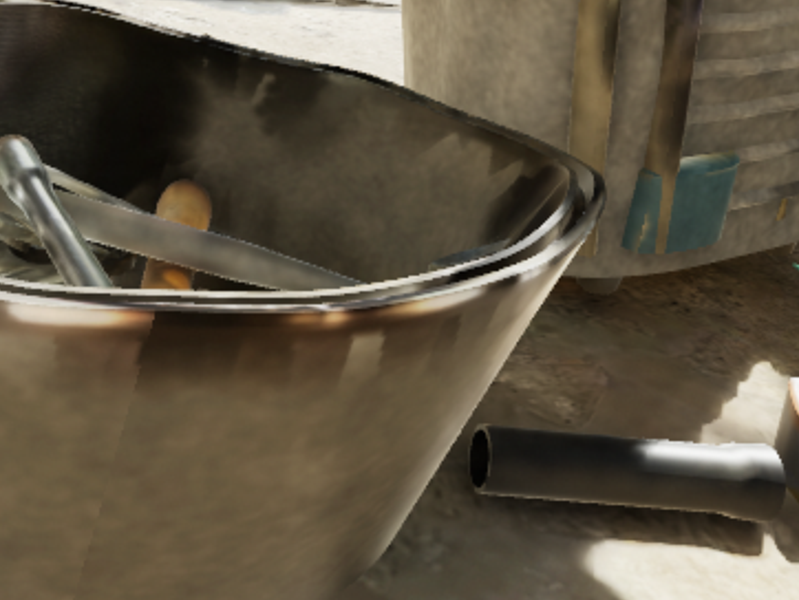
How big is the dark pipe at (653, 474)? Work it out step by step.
Physical span: about 14.1 cm
Edge pixels: (468, 461), (785, 484)
Apparent span = sqrt((785 - 468)^2 + (484 - 461)^2) = 318 px
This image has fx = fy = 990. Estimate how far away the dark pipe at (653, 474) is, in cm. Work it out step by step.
Depth = focal length * physical span / apparent span = 990 * 14.1 / 318 = 43.9 cm
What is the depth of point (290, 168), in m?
0.56
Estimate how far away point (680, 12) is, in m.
0.52
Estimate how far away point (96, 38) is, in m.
0.54
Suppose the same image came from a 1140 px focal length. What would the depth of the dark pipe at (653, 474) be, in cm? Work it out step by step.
Depth = focal length * physical span / apparent span = 1140 * 14.1 / 318 = 50.5 cm
